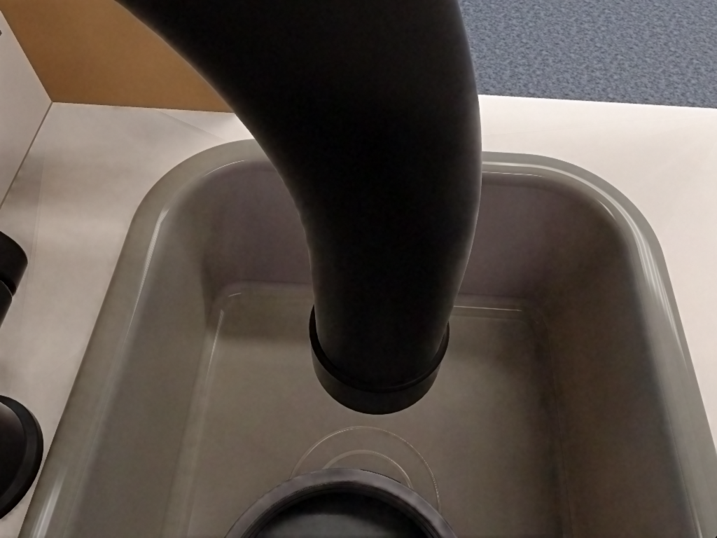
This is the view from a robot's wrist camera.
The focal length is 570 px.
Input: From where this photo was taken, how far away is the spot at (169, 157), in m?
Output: 0.210 m.
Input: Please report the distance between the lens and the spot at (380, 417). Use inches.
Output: 8.8 in.
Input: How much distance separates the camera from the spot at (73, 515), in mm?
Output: 142 mm.
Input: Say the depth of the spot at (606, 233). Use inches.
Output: 7.8 in.
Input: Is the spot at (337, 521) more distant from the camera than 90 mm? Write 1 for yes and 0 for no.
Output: 1
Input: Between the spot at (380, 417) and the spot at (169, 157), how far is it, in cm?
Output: 12.7 cm.
